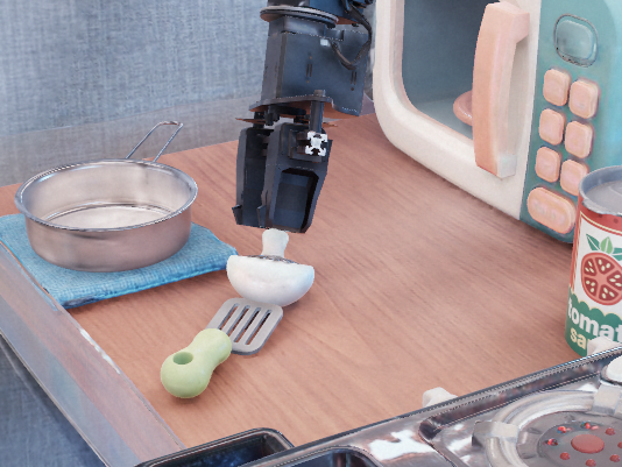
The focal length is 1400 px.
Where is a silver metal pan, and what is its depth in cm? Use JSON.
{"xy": [75, 216], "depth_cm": 79.4}
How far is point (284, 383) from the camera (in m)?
0.663
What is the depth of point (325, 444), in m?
0.538
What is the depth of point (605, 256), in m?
0.656
